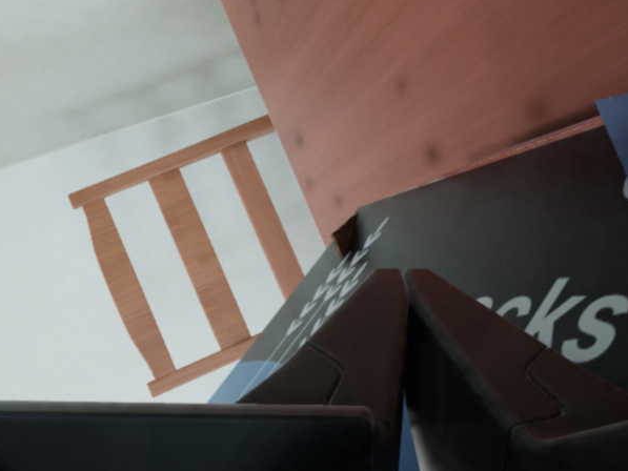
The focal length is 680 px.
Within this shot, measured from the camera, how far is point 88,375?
168.4cm

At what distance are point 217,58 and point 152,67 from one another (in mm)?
175

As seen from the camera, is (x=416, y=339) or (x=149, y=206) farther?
(x=149, y=206)

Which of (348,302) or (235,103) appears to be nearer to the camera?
(348,302)

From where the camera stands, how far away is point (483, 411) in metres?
0.063

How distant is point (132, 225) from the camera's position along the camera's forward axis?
178.7 cm

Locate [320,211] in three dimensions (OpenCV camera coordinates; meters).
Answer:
(0.006, -0.021, 0.611)

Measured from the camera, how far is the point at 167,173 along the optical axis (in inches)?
50.63

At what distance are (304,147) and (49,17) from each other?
2.313ft

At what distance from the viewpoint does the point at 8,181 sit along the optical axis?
67.85 inches

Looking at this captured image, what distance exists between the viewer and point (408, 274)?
0.331 feet

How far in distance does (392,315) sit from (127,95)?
159.7 centimetres

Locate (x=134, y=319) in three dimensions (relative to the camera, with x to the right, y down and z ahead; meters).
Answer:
(-0.329, 0.153, 1.242)

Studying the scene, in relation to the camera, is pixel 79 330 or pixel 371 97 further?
pixel 79 330

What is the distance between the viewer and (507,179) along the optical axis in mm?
191

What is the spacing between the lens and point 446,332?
0.077 metres

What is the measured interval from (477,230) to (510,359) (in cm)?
11.6
